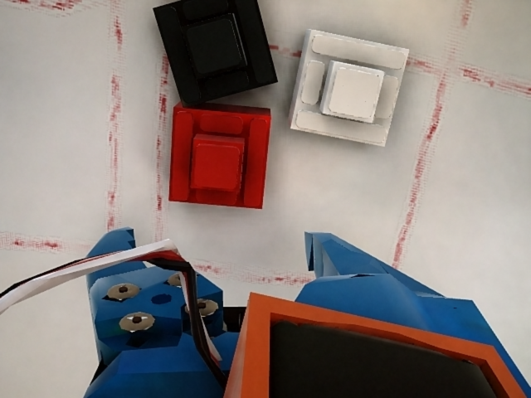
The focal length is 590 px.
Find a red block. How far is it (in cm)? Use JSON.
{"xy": [224, 162], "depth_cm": 18.4}
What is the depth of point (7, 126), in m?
0.212
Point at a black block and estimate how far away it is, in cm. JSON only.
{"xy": [202, 65], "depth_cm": 17.6}
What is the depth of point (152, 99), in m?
0.209
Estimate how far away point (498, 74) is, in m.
0.208
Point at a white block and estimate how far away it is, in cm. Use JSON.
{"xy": [358, 85], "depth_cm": 17.8}
